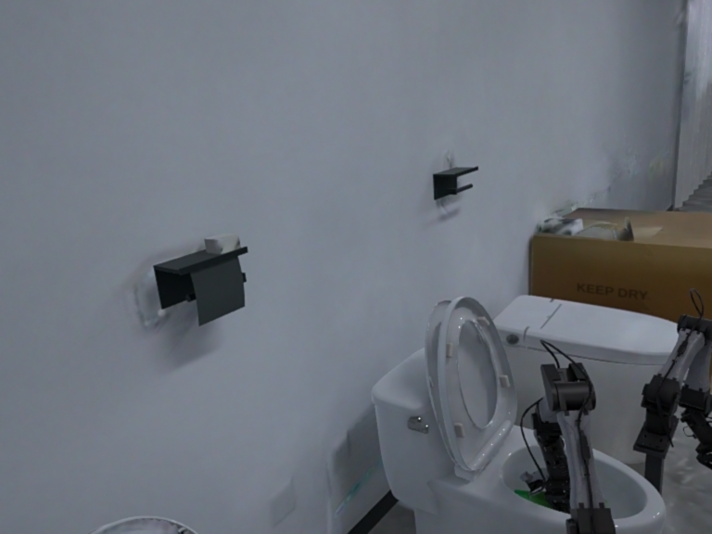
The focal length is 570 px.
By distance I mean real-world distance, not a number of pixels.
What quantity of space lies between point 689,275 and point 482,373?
129.4 cm

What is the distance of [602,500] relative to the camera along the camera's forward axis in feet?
3.77

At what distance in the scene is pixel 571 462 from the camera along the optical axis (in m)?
1.19

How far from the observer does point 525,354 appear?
217.1 centimetres

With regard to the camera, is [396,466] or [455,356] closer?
[455,356]

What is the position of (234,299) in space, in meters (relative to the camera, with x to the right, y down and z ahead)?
(-0.263, 0.071, 1.228)

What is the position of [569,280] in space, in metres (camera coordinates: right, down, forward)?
(1.033, 0.065, 2.748)

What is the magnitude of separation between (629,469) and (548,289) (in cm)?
140.7

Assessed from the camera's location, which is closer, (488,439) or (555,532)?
(555,532)

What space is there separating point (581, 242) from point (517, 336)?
2.514 ft

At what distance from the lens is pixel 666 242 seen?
2.48 metres

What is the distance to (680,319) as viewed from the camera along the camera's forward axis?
173.0cm

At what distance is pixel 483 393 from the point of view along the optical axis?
1.69 metres

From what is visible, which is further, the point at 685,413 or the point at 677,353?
the point at 685,413

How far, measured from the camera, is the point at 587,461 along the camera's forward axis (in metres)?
1.17

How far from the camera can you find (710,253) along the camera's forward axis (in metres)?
2.35

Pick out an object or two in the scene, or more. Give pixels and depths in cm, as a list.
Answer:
- white toilet seat (458,416): 149.4 cm
- dark grey curved sheet (215,303): 118.7 cm

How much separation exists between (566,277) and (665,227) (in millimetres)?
521
